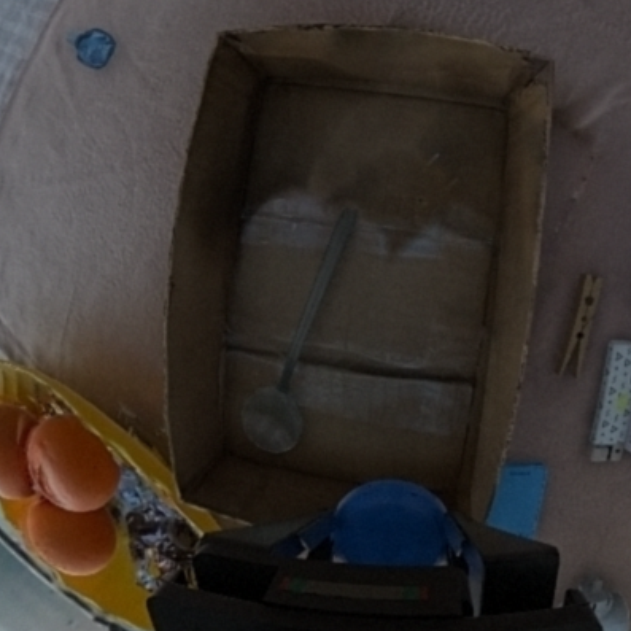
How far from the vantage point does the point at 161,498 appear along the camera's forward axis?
0.25 metres

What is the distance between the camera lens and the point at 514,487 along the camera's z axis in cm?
26.2

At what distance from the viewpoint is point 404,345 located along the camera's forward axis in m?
0.26

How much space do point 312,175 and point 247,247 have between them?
0.199ft

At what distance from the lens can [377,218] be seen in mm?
256

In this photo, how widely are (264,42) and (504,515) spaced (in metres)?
0.33

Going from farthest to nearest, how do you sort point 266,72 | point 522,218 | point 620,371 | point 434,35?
point 266,72, point 620,371, point 522,218, point 434,35

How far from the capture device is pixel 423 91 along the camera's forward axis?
236mm

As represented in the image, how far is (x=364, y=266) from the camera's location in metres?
0.26

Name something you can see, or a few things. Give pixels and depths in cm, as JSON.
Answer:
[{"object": "brown cardboard box", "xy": [274, 104], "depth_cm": 25.9}, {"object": "grey plastic spoon", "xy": [283, 425], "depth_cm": 29.0}, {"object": "white patterned lighter", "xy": [607, 431], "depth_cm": 23.6}]

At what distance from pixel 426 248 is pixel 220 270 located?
12.5 cm

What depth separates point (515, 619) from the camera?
7.6cm

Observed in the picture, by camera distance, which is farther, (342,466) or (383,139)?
(342,466)

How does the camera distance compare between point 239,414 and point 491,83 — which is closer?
point 491,83

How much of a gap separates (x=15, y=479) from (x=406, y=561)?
287mm

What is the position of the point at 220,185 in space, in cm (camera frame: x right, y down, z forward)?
(-5.7, -7.2, 24.6)

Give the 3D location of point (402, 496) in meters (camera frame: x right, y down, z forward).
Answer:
(0.030, 0.072, 0.165)

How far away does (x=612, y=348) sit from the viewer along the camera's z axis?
229mm
